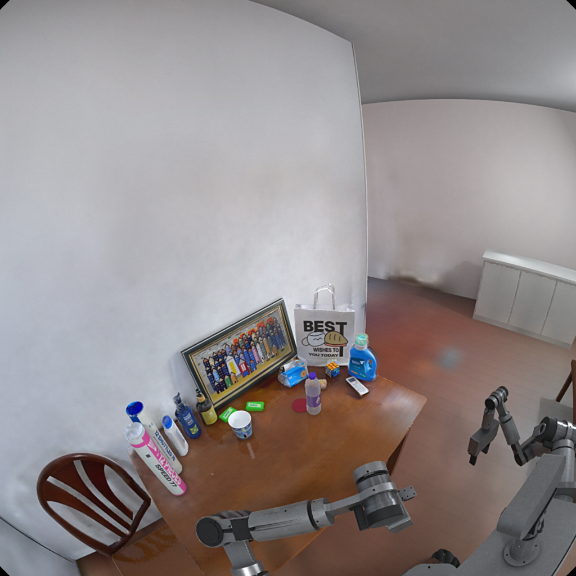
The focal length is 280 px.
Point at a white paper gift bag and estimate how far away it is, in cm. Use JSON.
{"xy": [332, 336], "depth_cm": 135.9}
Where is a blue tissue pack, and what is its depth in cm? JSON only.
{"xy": [298, 371], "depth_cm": 133.3}
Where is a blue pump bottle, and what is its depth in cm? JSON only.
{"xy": [190, 424], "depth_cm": 99.8}
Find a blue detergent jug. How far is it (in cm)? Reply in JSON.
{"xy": [363, 372], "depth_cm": 127.6}
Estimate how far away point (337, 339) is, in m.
1.359
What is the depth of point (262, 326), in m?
1.395
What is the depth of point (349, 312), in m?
1.278
